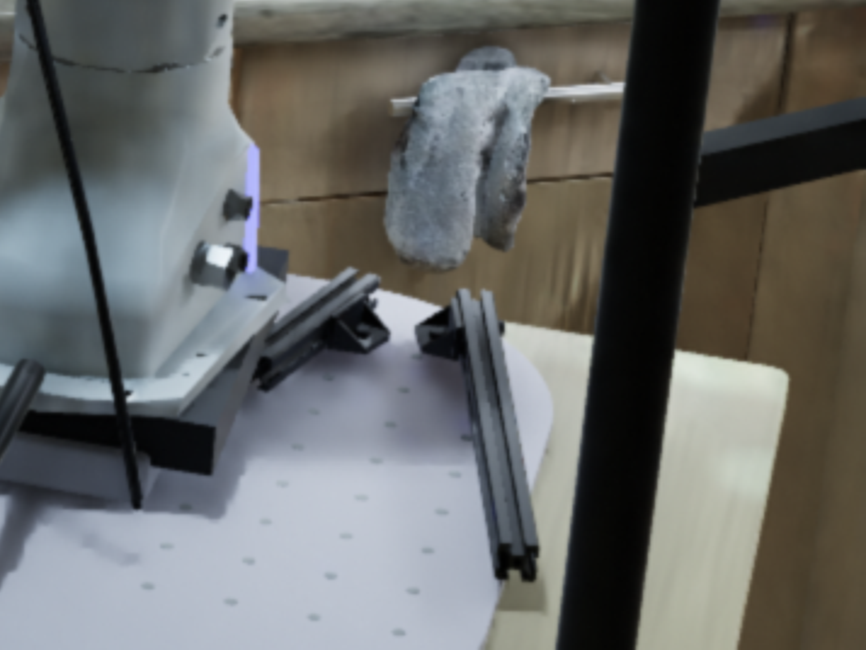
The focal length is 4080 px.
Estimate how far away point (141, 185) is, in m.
2.016
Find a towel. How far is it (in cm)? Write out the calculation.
Pixel: (462, 158)
Endpoints: (439, 273), (485, 46)
Size in the image = √((485 − 439)² + (273 − 46)²) = 232 px
Real size ≈ 16.2 cm
Depth = focal length × real size ÷ size in the image = 4080 × 16.2 ÷ 232 = 284.9 cm
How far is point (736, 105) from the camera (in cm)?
294.3
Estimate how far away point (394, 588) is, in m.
1.939
